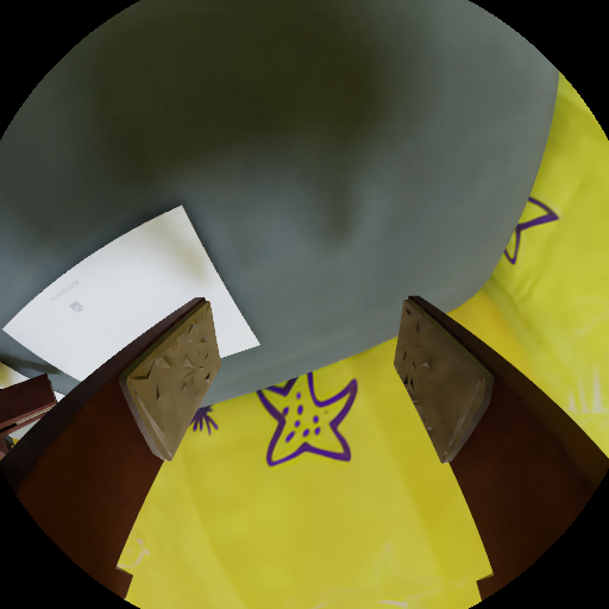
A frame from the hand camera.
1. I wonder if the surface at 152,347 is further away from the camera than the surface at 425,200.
nope
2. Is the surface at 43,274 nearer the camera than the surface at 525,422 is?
nope
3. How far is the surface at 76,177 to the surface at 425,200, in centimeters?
approximately 13.7 cm
